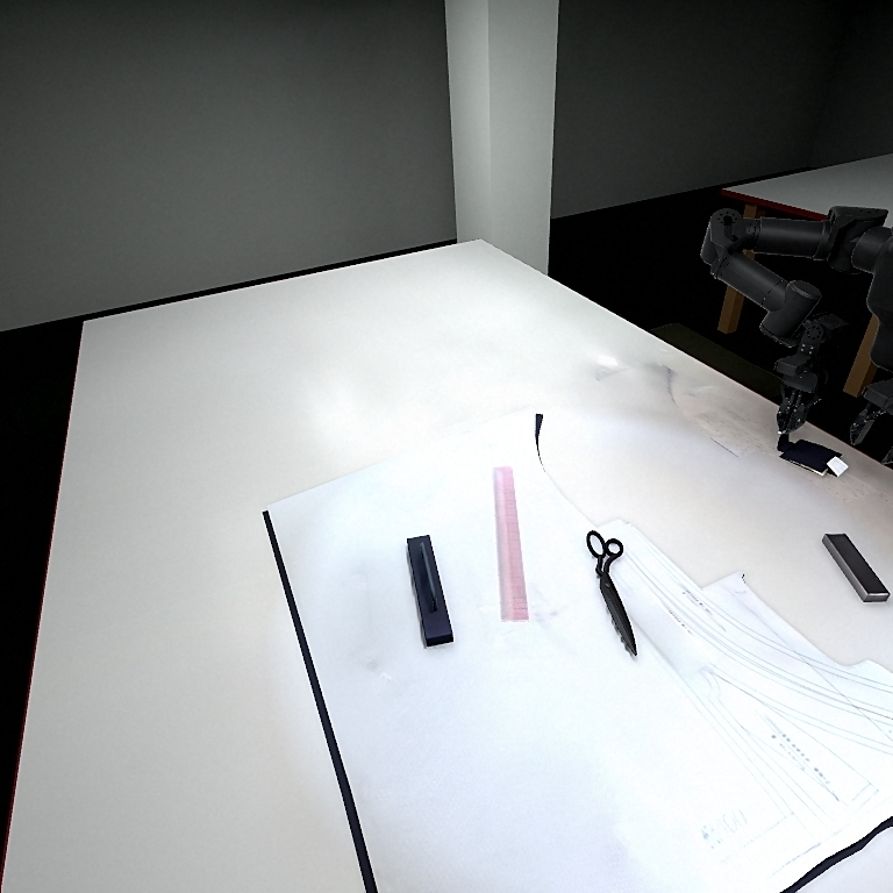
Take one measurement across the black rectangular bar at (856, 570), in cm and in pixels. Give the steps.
Physical size ≈ 15.7 cm
Endpoints: (829, 533), (879, 602)
Size in the image = √((879 - 829)² + (602 - 533)²) = 85 px
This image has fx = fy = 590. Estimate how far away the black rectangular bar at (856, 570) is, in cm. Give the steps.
Distance from the camera = focal length · physical size / size in the image = 590 · 15.7 / 85 = 109.0 cm
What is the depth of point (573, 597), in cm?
112.5
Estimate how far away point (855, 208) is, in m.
1.38
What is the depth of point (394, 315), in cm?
225.5
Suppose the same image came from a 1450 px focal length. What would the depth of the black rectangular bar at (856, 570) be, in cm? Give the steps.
Distance from the camera = focal length · physical size / size in the image = 1450 · 15.7 / 85 = 267.8 cm
